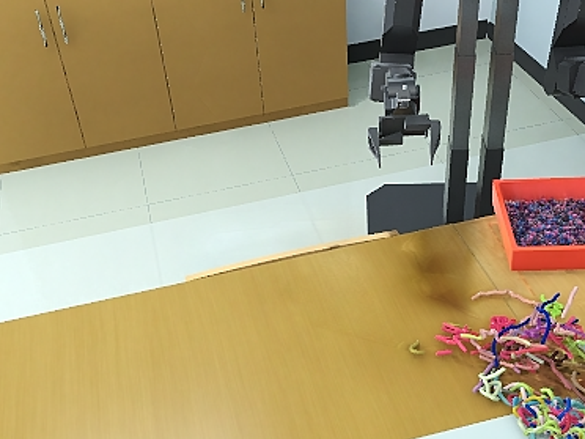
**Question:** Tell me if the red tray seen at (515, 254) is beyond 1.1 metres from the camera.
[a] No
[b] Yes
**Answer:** b

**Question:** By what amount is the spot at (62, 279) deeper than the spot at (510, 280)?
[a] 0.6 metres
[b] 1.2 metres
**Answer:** b

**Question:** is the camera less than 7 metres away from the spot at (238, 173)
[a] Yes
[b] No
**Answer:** a

